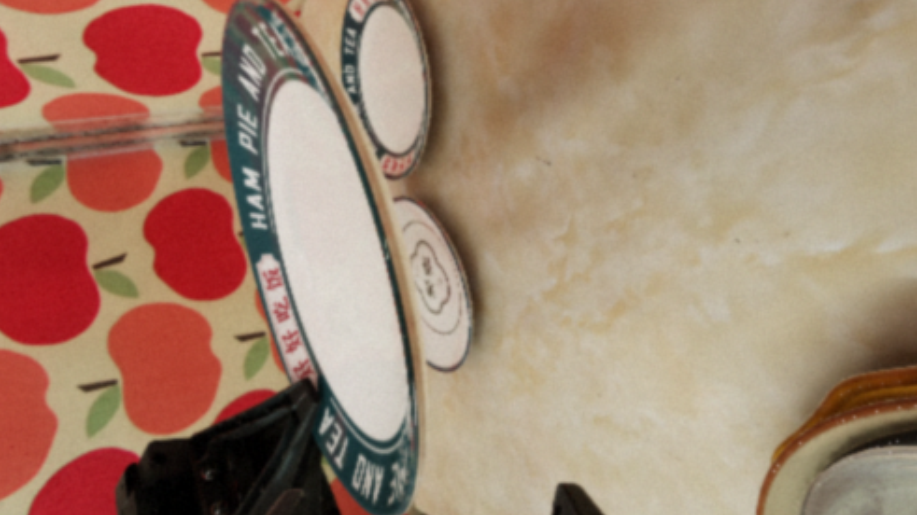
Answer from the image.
[request] If the end effector should aim straight at the white plate at (281,122), what in-plane move is needed? Measure in metres. Round it. Reply in plain English.
[reply] The horizontal and vertical correction to target the white plate at (281,122) is 0.06 m left and 0.05 m up.
[request] What is the Euclidean distance from the gripper fingertips to the surface at (346,286)? Measure in metres. Round it. Reply in plain English.
[reply] The gap from the gripper tips to the surface at (346,286) is around 0.09 m.
[request] Checking alignment with the surface at (910,146): does the arm go left or right? Reply in plain English.
[reply] To reach the surface at (910,146), the hand has to go right.
[request] Which way, up or down in its own camera frame, should the end effector shift to point directly at the surface at (910,146)? Reply in plain English.
[reply] In the wrist camera image, pointing straight at the surface at (910,146) requires the gripper to move up.
[request] how far is the white plate at (281,122) in front of gripper along the direction its pointing
Measure in metres. Round it. Reply in plain English.
[reply] The forward offset of the white plate at (281,122) from the gripper's fingertips along the gripper's axis is 0.13 m.
